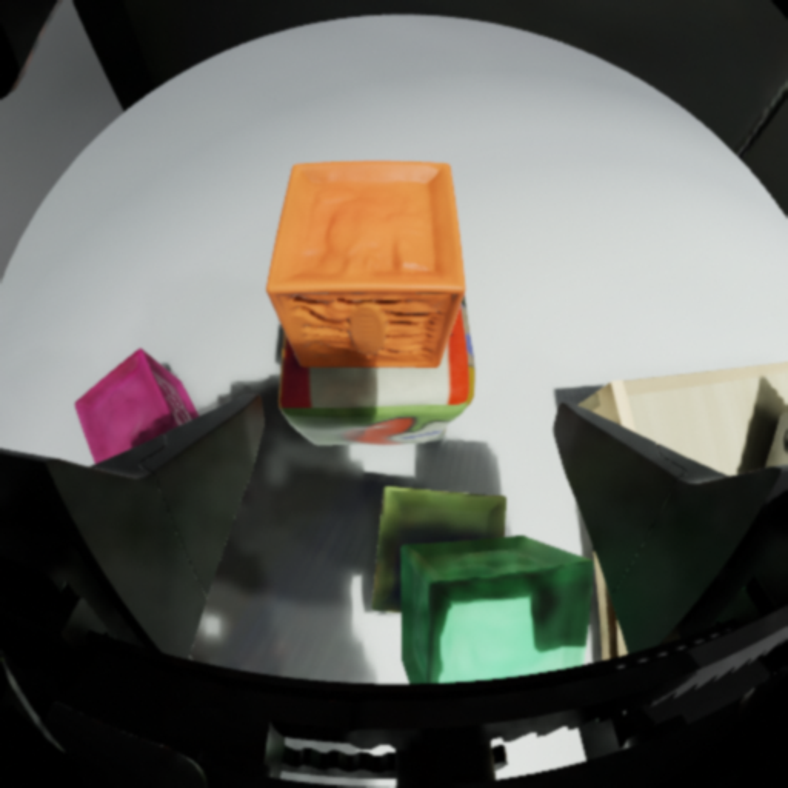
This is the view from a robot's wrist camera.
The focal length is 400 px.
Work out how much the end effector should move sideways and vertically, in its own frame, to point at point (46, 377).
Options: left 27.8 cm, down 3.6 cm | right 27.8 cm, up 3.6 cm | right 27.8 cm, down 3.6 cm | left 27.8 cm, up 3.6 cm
left 27.8 cm, down 3.6 cm
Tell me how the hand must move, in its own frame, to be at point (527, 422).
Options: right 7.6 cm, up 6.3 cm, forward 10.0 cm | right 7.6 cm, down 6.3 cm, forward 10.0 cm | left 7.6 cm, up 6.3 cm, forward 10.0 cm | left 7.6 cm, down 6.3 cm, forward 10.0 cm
right 7.6 cm, down 6.3 cm, forward 10.0 cm
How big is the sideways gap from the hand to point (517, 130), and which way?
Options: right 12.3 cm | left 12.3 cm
right 12.3 cm
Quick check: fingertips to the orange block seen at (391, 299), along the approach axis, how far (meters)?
0.009 m.
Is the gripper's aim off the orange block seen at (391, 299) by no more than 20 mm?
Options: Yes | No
No
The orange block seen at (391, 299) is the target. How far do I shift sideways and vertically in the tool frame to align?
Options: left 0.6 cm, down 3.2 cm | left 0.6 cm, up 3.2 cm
left 0.6 cm, up 3.2 cm
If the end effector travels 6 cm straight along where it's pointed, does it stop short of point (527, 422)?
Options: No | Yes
Yes
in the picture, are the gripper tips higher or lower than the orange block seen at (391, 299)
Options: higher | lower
lower
